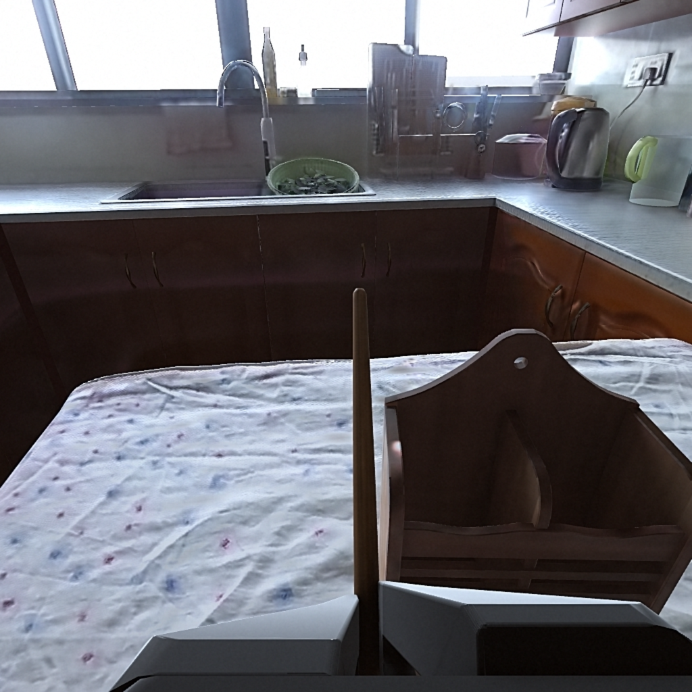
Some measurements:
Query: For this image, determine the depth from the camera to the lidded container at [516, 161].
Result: Roughly 156.7 cm from the viewpoint.
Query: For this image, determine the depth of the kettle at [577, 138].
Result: Roughly 133.9 cm from the viewpoint.
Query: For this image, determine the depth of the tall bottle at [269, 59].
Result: Roughly 159.8 cm from the viewpoint.
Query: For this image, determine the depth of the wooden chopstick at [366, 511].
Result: Roughly 10.7 cm from the viewpoint.
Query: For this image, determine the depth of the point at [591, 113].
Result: Roughly 130.9 cm from the viewpoint.
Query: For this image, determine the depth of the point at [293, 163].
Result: Roughly 155.8 cm from the viewpoint.
